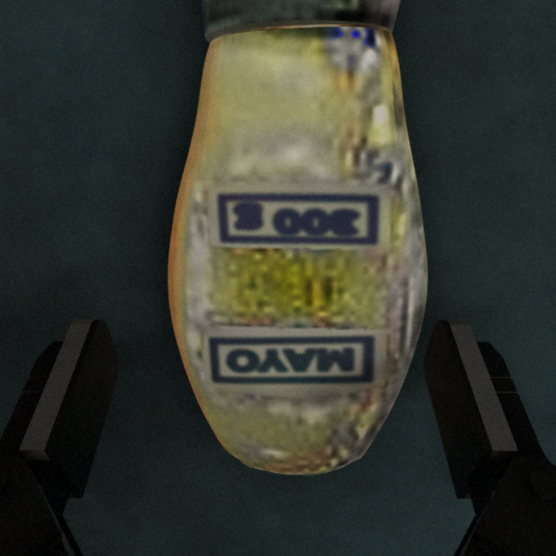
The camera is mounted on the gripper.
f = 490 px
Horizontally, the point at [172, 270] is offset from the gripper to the left.
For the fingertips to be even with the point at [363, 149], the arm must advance 1.3 cm.
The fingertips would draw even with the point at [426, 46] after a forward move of 6.4 cm.
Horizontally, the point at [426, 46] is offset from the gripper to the right.
